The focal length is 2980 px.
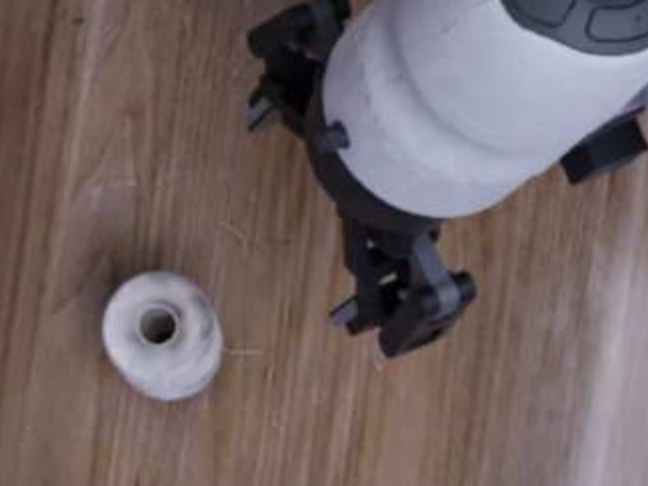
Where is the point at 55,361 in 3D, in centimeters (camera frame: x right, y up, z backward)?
(-13.4, -5.9, -148.0)

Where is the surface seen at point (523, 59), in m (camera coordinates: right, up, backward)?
(0.065, 0.060, -0.975)

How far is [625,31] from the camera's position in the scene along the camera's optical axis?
965mm

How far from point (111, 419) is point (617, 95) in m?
0.541

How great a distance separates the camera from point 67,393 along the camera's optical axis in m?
1.477

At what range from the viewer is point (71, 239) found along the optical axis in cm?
148.8

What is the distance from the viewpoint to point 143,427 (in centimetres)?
147.5

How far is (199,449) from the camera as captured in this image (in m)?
1.473

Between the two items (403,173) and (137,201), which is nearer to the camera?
(403,173)

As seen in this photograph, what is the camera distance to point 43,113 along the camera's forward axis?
149.7 cm

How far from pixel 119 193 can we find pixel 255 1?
0.391 ft

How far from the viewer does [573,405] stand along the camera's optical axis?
147.4 cm

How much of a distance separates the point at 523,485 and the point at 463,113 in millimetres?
481

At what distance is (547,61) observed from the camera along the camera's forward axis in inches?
38.25

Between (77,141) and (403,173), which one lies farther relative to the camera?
(77,141)

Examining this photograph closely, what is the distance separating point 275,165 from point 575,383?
0.185 meters
